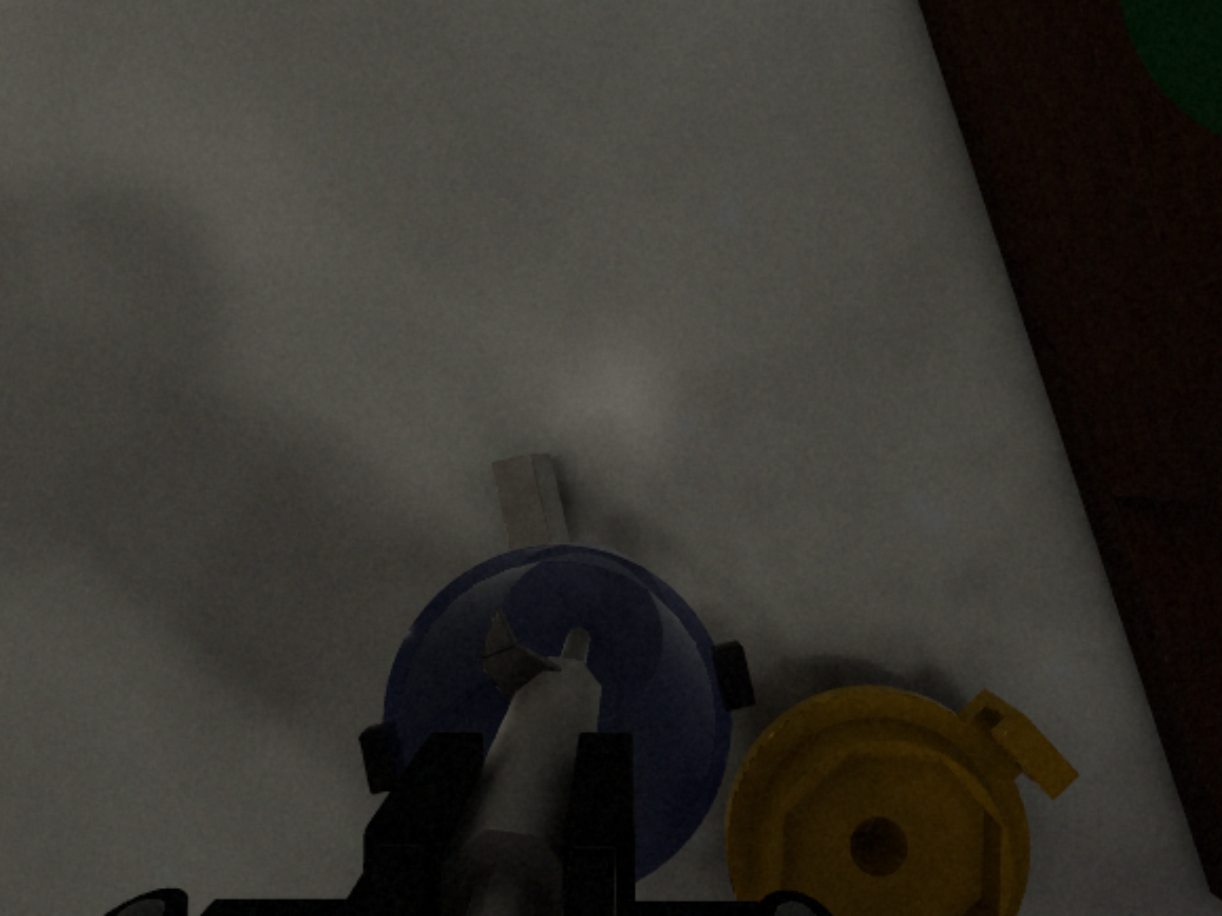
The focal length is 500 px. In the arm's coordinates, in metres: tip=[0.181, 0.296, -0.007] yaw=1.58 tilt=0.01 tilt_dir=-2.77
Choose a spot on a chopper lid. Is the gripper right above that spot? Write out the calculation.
Chopper lid: at (902, 857)
Where the gripper would land: (584, 608)
Offset right in the picture ≈ 0.075 m
Offset up in the picture ≈ -0.049 m
Picture right, in the arm's axes = (cos(yaw), sin(yaw)) = (cos(1.58), sin(1.58)) = (-0.009, 1.000)
Picture up, in the arm's axes = (-sin(yaw), cos(yaw)) = (-1.000, -0.009)
Move = offset right * picture right + offset up * picture up = 0.075 * (-0.009, 1.000) + (-0.049) * (-1.000, -0.009) = (0.048, 0.075) m
Target = tip + move = (0.181, 0.296) + (0.048, 0.075) = (0.229, 0.371) m
Distance to move = sqrt(0.048^2 + 0.075^2) = 0.089 m
Lined up (within 0.02 m)? 0.089 >= 0.02, so no
